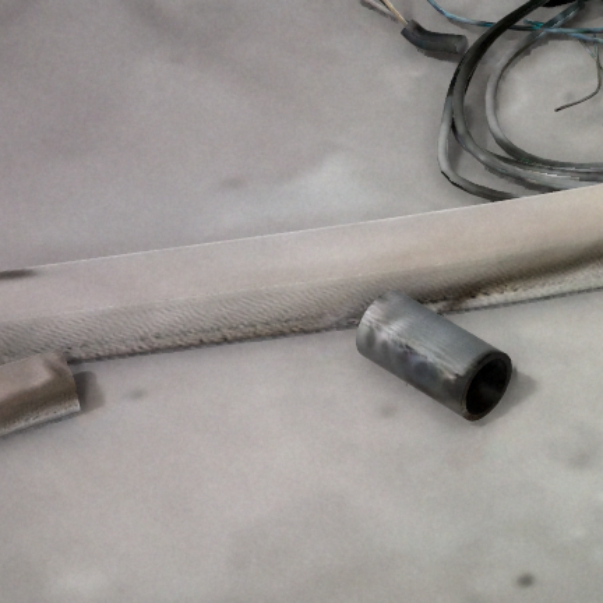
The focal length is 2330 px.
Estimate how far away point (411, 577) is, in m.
0.91
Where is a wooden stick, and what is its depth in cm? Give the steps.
Pixel: (201, 296)
Edge pixels: (263, 236), (278, 334)
Span in pixels = √((278 - 263)² + (334 - 236)²) = 99 px
Real span ≈ 4.4 cm
Distance from the camera = focal length · real span / span in pixels = 2330 · 4.4 / 99 = 103.6 cm
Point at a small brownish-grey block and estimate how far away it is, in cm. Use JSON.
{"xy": [23, 397], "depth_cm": 98.0}
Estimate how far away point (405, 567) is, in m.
0.92
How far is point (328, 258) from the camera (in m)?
1.01
